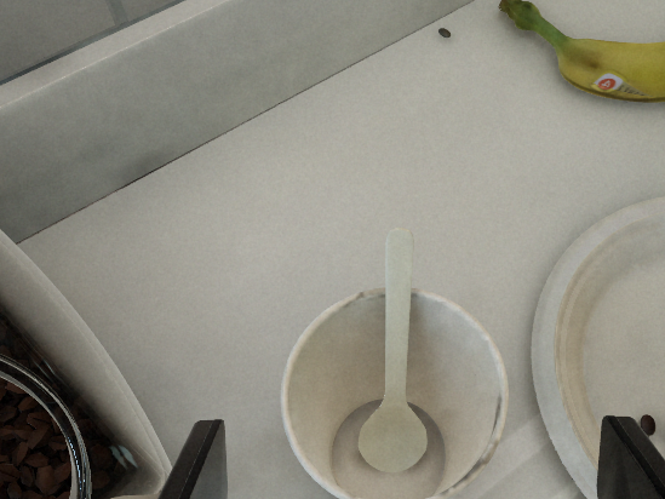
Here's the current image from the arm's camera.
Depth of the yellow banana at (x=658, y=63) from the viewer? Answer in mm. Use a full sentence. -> From where the picture was taken, the yellow banana at (x=658, y=63) is about 467 mm away.
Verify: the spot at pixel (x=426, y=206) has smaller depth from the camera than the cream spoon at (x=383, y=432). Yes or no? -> no
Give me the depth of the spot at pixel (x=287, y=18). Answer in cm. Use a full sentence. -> The z-distance from the camera to the spot at pixel (x=287, y=18) is 44.4 cm.
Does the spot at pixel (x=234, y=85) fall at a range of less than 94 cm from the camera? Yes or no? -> yes
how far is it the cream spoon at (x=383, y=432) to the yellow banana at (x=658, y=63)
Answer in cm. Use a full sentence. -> The actual distance between the cream spoon at (x=383, y=432) and the yellow banana at (x=658, y=63) is close to 30.5 cm.
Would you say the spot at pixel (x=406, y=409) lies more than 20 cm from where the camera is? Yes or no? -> yes
